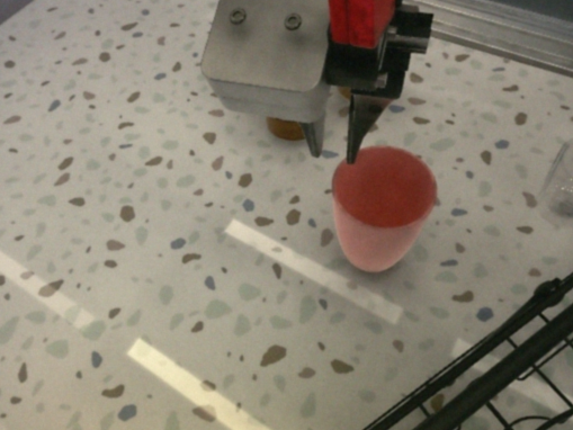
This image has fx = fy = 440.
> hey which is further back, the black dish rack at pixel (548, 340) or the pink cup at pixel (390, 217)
pink cup
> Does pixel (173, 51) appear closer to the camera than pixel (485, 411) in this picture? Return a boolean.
false
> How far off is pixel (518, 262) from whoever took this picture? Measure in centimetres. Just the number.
40.2
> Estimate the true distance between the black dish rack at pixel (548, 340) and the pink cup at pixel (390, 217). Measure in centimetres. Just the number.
31.5
